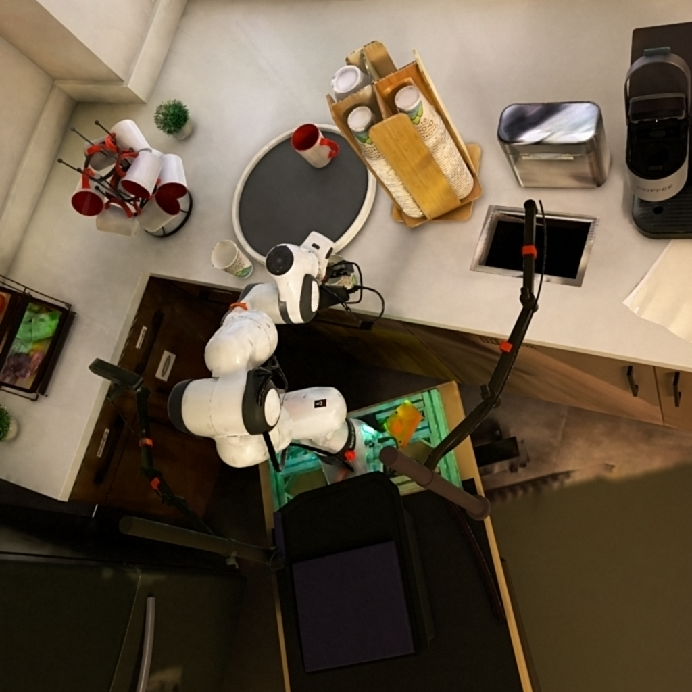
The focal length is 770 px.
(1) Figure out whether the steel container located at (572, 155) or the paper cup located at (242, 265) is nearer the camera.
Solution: steel container
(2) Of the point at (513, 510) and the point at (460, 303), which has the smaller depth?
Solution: point at (460, 303)
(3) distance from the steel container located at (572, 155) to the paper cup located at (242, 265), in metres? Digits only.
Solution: 0.95
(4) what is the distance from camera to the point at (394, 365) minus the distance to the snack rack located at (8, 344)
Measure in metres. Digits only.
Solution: 0.39
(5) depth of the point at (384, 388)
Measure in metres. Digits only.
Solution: 2.94
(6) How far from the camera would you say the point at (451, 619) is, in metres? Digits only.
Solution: 1.84
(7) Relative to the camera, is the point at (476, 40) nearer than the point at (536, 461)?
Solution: Yes.
